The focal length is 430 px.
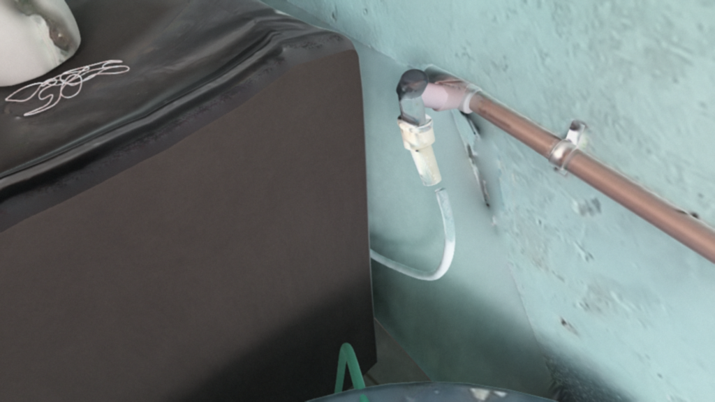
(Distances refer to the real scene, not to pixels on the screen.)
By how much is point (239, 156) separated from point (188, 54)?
13.4 centimetres

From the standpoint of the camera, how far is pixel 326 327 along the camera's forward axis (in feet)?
2.767

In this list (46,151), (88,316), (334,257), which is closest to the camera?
(46,151)

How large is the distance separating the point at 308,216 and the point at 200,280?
0.164 metres

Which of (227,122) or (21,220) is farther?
(227,122)

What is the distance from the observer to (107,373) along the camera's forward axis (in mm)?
499

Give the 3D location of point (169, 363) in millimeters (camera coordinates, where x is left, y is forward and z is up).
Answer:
(244, 563, -211)

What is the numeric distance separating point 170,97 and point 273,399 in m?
0.646

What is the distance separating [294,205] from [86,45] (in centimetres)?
32.6

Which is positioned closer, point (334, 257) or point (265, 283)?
point (265, 283)

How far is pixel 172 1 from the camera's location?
1.801 feet

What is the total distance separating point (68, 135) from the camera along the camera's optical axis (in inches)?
16.50

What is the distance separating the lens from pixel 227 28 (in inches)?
19.05

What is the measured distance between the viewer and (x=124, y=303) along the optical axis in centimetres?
45.9

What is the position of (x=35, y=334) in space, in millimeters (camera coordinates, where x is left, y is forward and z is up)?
(303, 409, -126)

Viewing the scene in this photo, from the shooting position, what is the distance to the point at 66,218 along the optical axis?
1.212 feet

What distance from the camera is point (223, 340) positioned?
62.3cm
